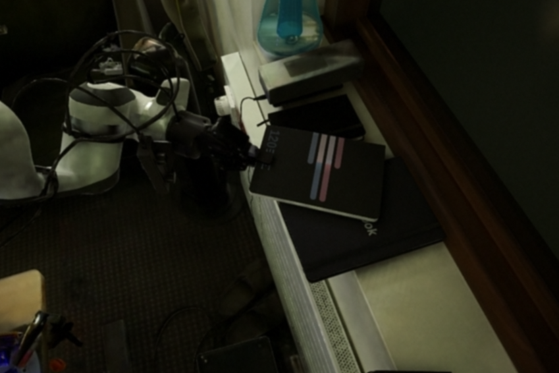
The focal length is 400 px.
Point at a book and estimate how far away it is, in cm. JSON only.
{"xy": [307, 168], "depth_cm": 63.2}
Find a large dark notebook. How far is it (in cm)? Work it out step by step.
Location: (317, 250)
Edges: (293, 246), (424, 196)
Size in the image = √((424 − 293)² + (246 − 196)²) = 140 px
Physical size ≈ 21.1 cm
Depth = focal length × physical size / size in the image = 400 × 21.1 / 140 = 60.3 cm
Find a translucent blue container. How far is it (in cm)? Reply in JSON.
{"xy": [280, 37], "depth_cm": 69.8}
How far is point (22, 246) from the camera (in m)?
1.830
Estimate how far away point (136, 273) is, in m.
1.706
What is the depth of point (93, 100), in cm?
60.4
